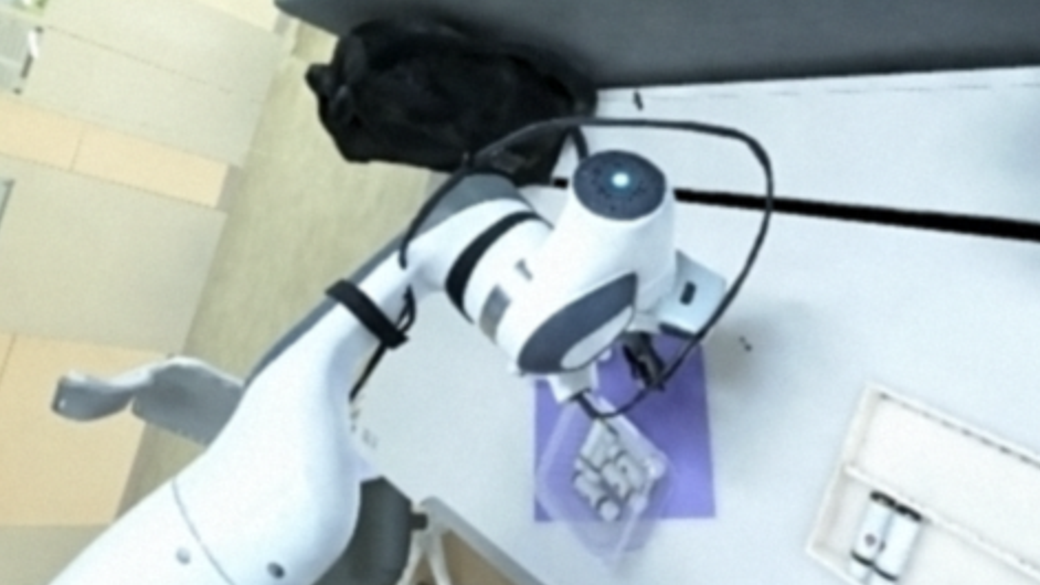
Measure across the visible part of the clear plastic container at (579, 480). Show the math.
Real size ≈ 18.2 cm
Edges: (551, 435), (651, 535)
Size in the image = √((651 − 551)² + (535 − 435)²) = 141 px
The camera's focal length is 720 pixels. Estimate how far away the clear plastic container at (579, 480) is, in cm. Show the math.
Distance from the camera = focal length × real size / size in the image = 720 × 18.2 / 141 = 92.9 cm
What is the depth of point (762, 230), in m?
0.577
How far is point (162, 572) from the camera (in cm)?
40.5
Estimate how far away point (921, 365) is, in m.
0.701
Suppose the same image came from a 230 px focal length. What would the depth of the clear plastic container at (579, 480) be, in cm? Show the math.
Distance from the camera = focal length × real size / size in the image = 230 × 18.2 / 141 = 29.7 cm
